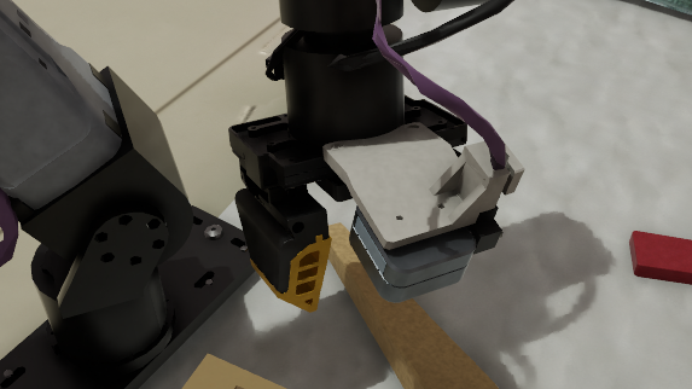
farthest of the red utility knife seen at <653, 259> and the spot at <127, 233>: the red utility knife seen at <653, 259>
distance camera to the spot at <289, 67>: 0.383 m
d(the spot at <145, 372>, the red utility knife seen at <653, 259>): 0.313 m
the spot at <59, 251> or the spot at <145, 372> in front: the spot at <59, 251>
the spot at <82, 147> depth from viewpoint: 0.354 m
